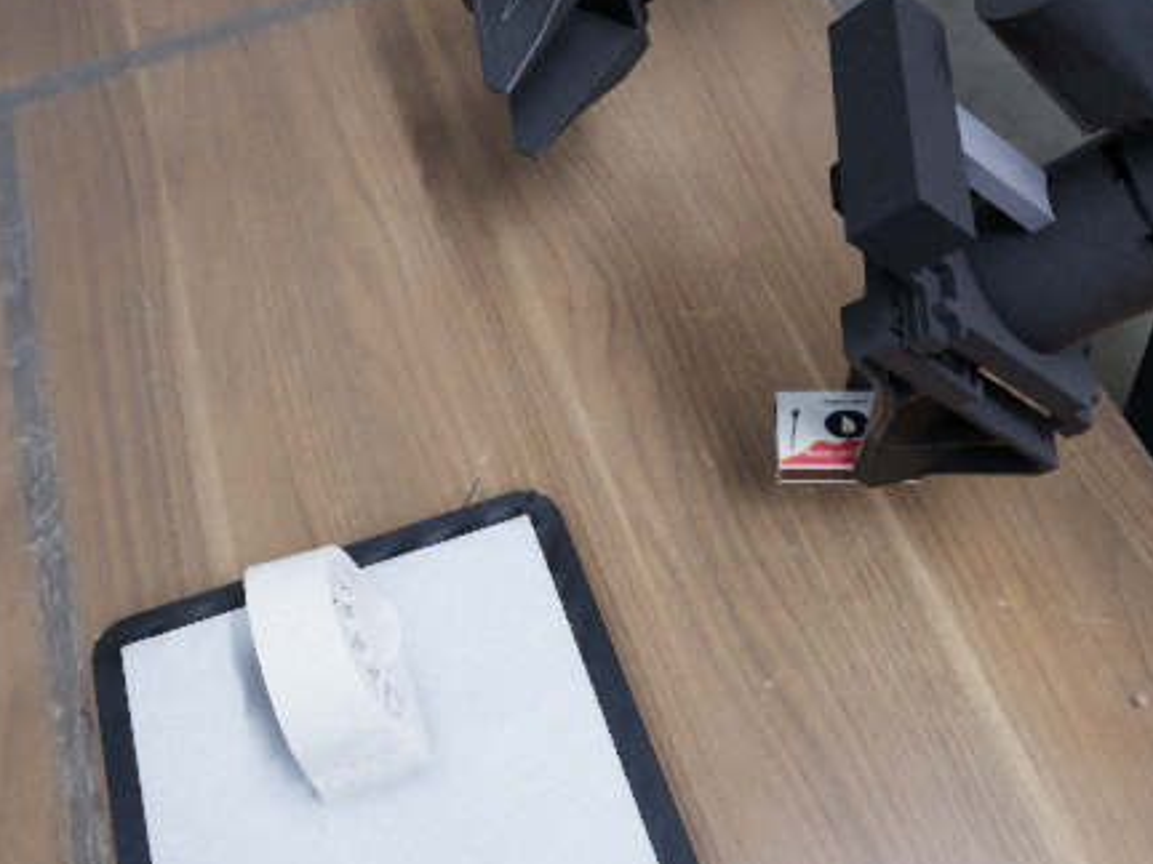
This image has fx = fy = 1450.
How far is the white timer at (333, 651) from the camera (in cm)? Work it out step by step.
Actual size ≈ 10.0 cm
Opposite edges: (301, 553), (379, 786)
Size in pixels = √((379 - 301)² + (786 - 553)²) = 246 px
Depth = focal length · actual size / size in pixels = 1450 · 10.0 / 246 = 58.9 cm
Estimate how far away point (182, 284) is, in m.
0.775
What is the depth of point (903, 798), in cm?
54.3
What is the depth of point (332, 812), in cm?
57.2
